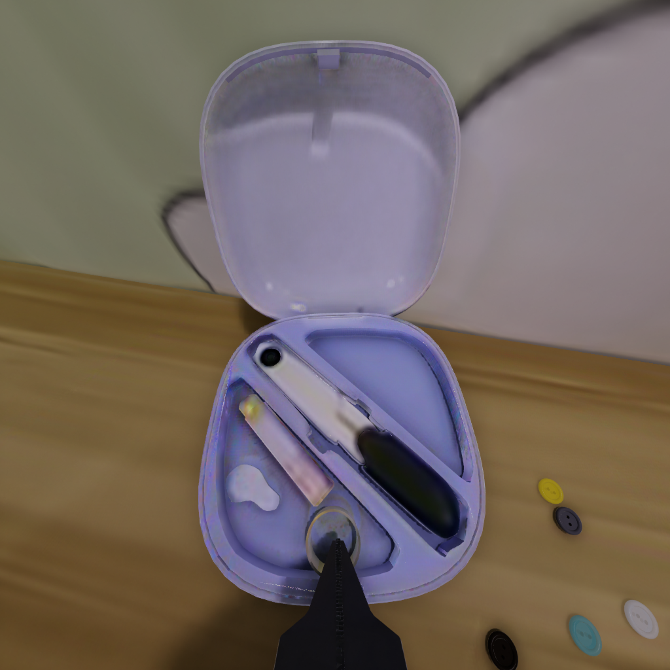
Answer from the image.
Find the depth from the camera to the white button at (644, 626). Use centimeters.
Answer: Its depth is about 10.3 centimeters.
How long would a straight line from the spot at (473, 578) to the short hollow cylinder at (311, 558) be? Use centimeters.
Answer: Close to 8.5 centimeters.
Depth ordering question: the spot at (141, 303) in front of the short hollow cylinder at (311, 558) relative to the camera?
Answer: No
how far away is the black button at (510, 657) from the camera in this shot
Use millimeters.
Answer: Depth: 99 millimeters.
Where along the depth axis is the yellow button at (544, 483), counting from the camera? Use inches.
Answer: The yellow button at (544, 483) sits about 5.1 inches away.
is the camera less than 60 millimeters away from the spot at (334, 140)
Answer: No
